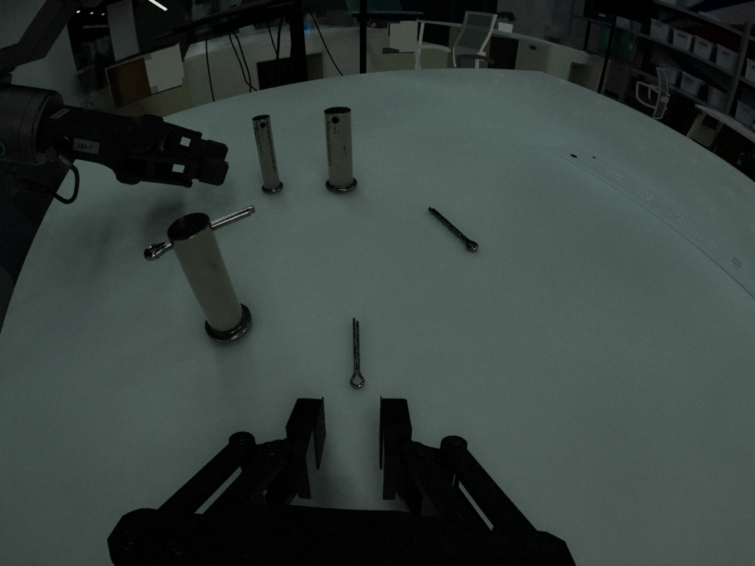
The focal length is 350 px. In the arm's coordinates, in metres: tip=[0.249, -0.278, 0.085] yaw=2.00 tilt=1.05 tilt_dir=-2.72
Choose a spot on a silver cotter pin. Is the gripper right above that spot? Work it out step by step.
Silver cotter pin: at (245, 214)
Spot straight below the gripper: (356, 436)
Offset right in the picture ≈ -0.048 m
Offset up in the picture ≈ 0.071 m
Picture right, in the arm's axes = (cos(yaw), sin(yaw)) = (cos(2.00), sin(2.00)) = (-0.416, 0.909)
Picture up, in the arm's axes = (-sin(yaw), cos(yaw)) = (-0.909, -0.416)
Move = offset right * picture right + offset up * picture up = -0.048 * (-0.416, 0.909) + 0.071 * (-0.909, -0.416) = (-0.045, -0.073) m
Target = tip + move = (0.249, -0.278) + (-0.045, -0.073) = (0.204, -0.351) m
Distance to move = sqrt((-0.045)^2 + (-0.073)^2) = 0.086 m
Lined up (within 0.02 m)? 0.086 >= 0.02, so no
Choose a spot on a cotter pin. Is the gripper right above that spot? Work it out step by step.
Cotter pin: at (358, 350)
Spot straight below the gripper: (356, 436)
Offset right in the picture ≈ -0.001 m
Offset up in the picture ≈ 0.042 m
Picture right, in the arm's axes = (cos(yaw), sin(yaw)) = (cos(2.00), sin(2.00)) = (-0.416, 0.909)
Picture up, in the arm's axes = (-sin(yaw), cos(yaw)) = (-0.909, -0.416)
Move = offset right * picture right + offset up * picture up = -0.001 * (-0.416, 0.909) + 0.042 * (-0.909, -0.416) = (-0.038, -0.018) m
Target = tip + move = (0.249, -0.278) + (-0.038, -0.018) = (0.211, -0.296) m
Distance to move = sqrt((-0.038)^2 + (-0.018)^2) = 0.042 m
Lined up (within 0.02 m)? 0.042 >= 0.02, so no
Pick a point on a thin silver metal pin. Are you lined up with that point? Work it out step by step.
Thin silver metal pin: at (263, 135)
Spot straight below the gripper: (356, 436)
Offset right in the picture ≈ -0.075 m
Offset up in the picture ≈ 0.194 m
Picture right, in the arm's axes = (cos(yaw), sin(yaw)) = (cos(2.00), sin(2.00)) = (-0.416, 0.909)
Picture up, in the arm's axes = (-sin(yaw), cos(yaw)) = (-0.909, -0.416)
Move = offset right * picture right + offset up * picture up = -0.075 * (-0.416, 0.909) + 0.194 * (-0.909, -0.416) = (-0.145, -0.149) m
Target = tip + move = (0.249, -0.278) + (-0.145, -0.149) = (0.104, -0.427) m
Distance to move = sqrt((-0.145)^2 + (-0.149)^2) = 0.208 m
Lined up (within 0.02 m)? 0.208 >= 0.02, so no
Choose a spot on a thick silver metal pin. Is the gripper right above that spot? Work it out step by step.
Thick silver metal pin: at (204, 267)
Spot straight below the gripper: (356, 436)
Offset right in the picture ≈ -0.064 m
Offset up in the picture ≈ 0.050 m
Picture right, in the arm's axes = (cos(yaw), sin(yaw)) = (cos(2.00), sin(2.00)) = (-0.416, 0.909)
Picture up, in the arm's axes = (-sin(yaw), cos(yaw)) = (-0.909, -0.416)
Move = offset right * picture right + offset up * picture up = -0.064 * (-0.416, 0.909) + 0.050 * (-0.909, -0.416) = (-0.019, -0.079) m
Target = tip + move = (0.249, -0.278) + (-0.019, -0.079) = (0.230, -0.357) m
Distance to move = sqrt((-0.019)^2 + (-0.079)^2) = 0.081 m
Lined up (within 0.02 m)? 0.081 >= 0.02, so no
